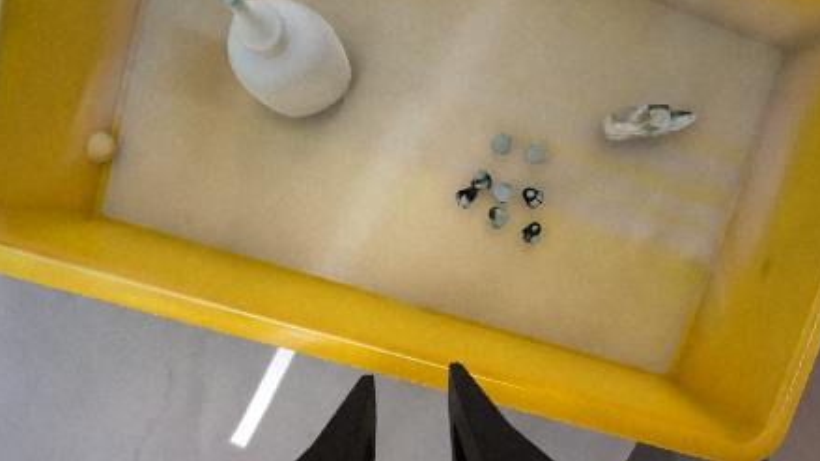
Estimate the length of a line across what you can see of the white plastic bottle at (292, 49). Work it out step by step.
Actual size: about 4.7 cm
Edge pixels: (229, 56), (341, 45)
Size in the image = sqrt((341 - 229)^2 + (56 - 45)^2) = 113 px
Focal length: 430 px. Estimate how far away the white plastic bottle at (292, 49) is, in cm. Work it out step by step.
Distance from the camera = focal length * actual size / size in the image = 430 * 4.7 / 113 = 17.9 cm
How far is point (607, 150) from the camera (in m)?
0.24
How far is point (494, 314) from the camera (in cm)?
24.9
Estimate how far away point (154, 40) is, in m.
0.22
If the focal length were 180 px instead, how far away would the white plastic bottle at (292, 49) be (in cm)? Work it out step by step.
Distance from the camera = focal length * actual size / size in the image = 180 * 4.7 / 113 = 7.5 cm
